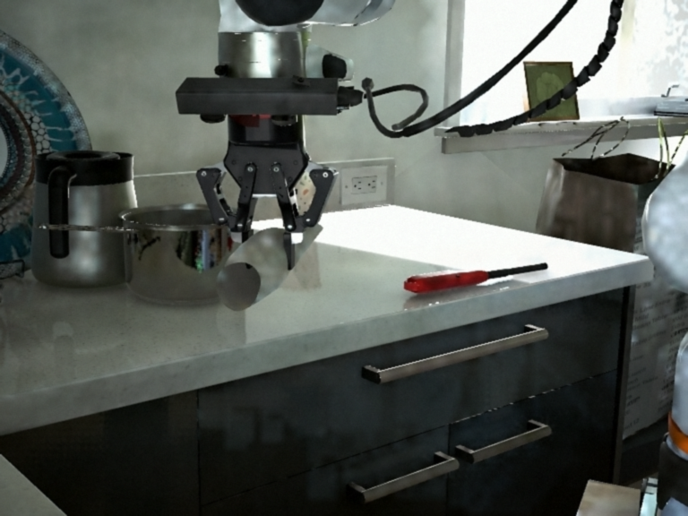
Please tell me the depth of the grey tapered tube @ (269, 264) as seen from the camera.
2.8 feet.
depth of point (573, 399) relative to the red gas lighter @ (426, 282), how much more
0.8 feet.
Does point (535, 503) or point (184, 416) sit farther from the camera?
Point (535, 503).
